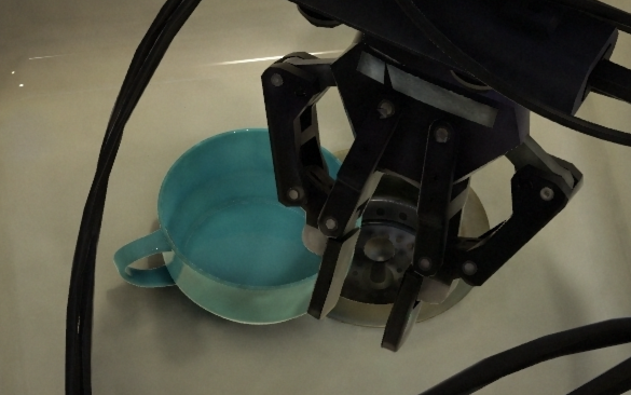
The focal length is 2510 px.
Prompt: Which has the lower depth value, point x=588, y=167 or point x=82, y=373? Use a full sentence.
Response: Point x=588, y=167 and point x=82, y=373 differ in depth, and the closer of them is point x=82, y=373.

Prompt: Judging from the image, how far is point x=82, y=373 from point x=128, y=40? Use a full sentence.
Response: The real-world distance between point x=82, y=373 and point x=128, y=40 is approximately 0.55 m.

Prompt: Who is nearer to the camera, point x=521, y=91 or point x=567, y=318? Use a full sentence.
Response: Looking at point x=521, y=91 and point x=567, y=318, what sits nearer the lens is point x=521, y=91.

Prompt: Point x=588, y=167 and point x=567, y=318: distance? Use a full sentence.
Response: Point x=588, y=167 and point x=567, y=318 sit about 0.09 m from each other.

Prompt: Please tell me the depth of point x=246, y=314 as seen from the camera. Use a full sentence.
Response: From the lens, point x=246, y=314 is about 1.24 m away.

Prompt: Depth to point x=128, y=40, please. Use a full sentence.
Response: Seen from the camera, point x=128, y=40 lies at a depth of 1.35 m.

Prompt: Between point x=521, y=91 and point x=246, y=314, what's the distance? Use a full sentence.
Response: A string stretched from point x=521, y=91 to point x=246, y=314 would measure 0.42 m.

